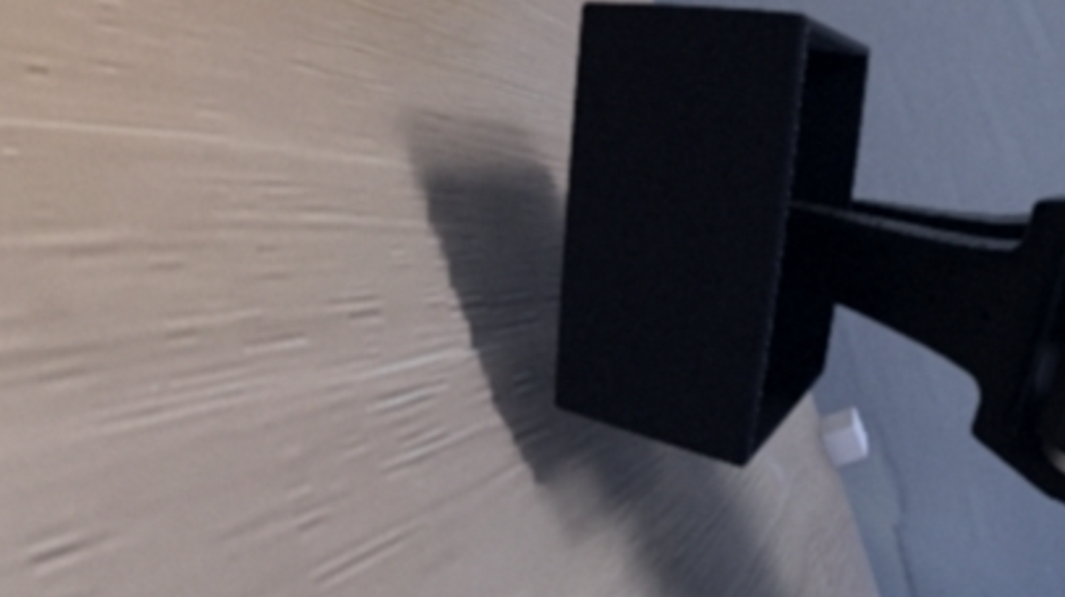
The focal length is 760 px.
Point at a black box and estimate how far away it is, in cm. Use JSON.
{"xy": [754, 124], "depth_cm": 10.5}
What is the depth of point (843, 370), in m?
0.429
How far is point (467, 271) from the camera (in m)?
0.151
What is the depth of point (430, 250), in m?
0.142
